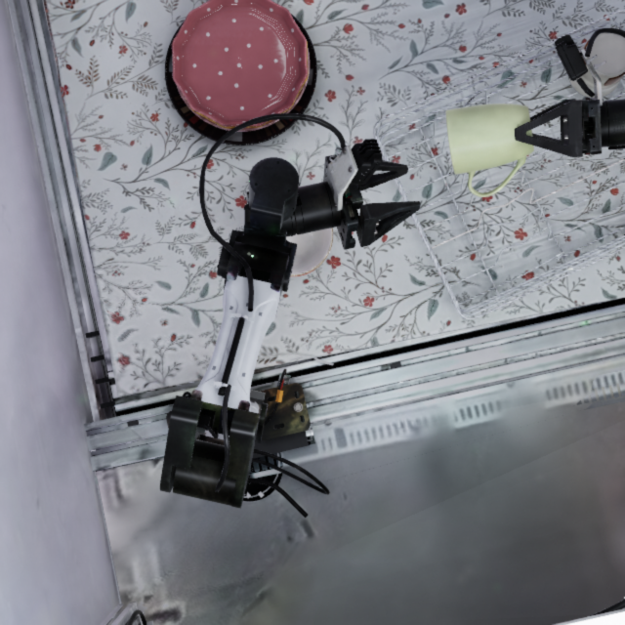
what is distance of the light green mug at <484, 130> to the camera
(in m) Leave out the unit.
=> 1.31
I'd like the distance from the camera to the point at <529, 44>. (in m) Leave out the unit.
=> 1.59
How far is the point at <318, 554> away from the light green mug at <484, 130>? (in m) Leave out the unit.
=> 0.65
What's the depth of the white wire dish rack at <427, 245> in this frame? (in m) Leave out the unit.
=> 1.45
nearer the camera? the point at <7, 227> or the point at <257, 343>
=> point at <257, 343>
How far does the point at <317, 499> sit from the white wire dish rack at <427, 245>? (in m) Leave out the unit.
=> 0.40
What's the z-distance of the point at <318, 554> from the camera? (in m) Leave out the unit.
=> 1.53
distance camera the point at <183, 25>
(in m) Leave out the unit.
=> 1.52
